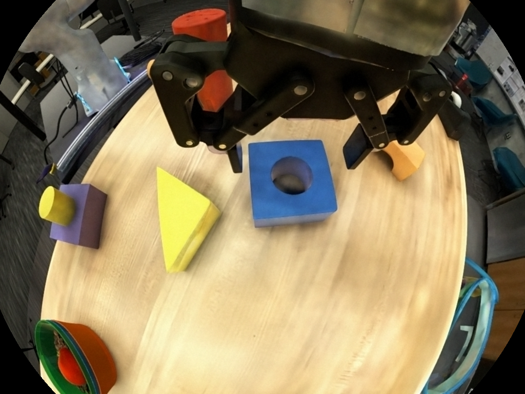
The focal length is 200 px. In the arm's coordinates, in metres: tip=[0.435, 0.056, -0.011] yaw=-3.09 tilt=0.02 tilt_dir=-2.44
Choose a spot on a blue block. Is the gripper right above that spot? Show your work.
Blue block: at (298, 160)
Where the gripper would land: (287, 187)
Error right in the picture ≈ 0.009 m
Error up in the picture ≈ 0.014 m
Picture right, in the arm's axes = (cos(yaw), sin(yaw)) = (cos(-3.09), sin(-3.09)) = (-0.999, -0.052)
Picture up, in the arm's axes = (-sin(yaw), cos(yaw)) = (0.052, -0.999)
Move = error right × picture right + error up × picture up = 0.009 × (-0.999, -0.052) + 0.014 × (0.052, -0.999) = (-0.008, -0.014) m
New position = tip + move = (0.435, 0.056) + (-0.008, -0.014) = (0.427, 0.042) m
Distance to move = √((-0.008)² + (-0.014)²) = 0.016 m
Lined up (within 0.02 m)? 0.016 < 0.02, so yes
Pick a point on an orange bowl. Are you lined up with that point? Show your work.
Orange bowl: at (92, 339)
Where the gripper would land: (287, 187)
Error right in the picture ≈ -0.238 m
Error up in the picture ≈ -0.184 m
Picture right, in the arm's axes = (cos(yaw), sin(yaw)) = (cos(-3.09), sin(-3.09)) = (-0.999, -0.052)
Picture up, in the arm's axes = (-sin(yaw), cos(yaw)) = (0.052, -0.999)
Move = error right × picture right + error up × picture up = -0.238 × (-0.999, -0.052) + (-0.184) × (0.052, -0.999) = (0.228, 0.196) m
New position = tip + move = (0.435, 0.056) + (0.228, 0.196) = (0.663, 0.252) m
Distance to move = √(0.228² + 0.196²) = 0.301 m
Lined up (within 0.02 m)? 0.301 ≥ 0.02, so no
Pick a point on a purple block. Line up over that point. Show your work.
Purple block: at (87, 202)
Where the gripper would land: (287, 187)
Error right in the picture ≈ -0.234 m
Error up in the picture ≈ -0.018 m
Picture right, in the arm's axes = (cos(yaw), sin(yaw)) = (cos(-3.09), sin(-3.09)) = (-0.999, -0.052)
Picture up, in the arm's axes = (-sin(yaw), cos(yaw)) = (0.052, -0.999)
Move = error right × picture right + error up × picture up = -0.234 × (-0.999, -0.052) + (-0.018) × (0.052, -0.999) = (0.233, 0.030) m
New position = tip + move = (0.435, 0.056) + (0.233, 0.030) = (0.668, 0.086) m
Distance to move = √(0.233² + 0.030²) = 0.235 m
Lined up to begin with (within 0.02 m)? 0.235 ≥ 0.02, so no
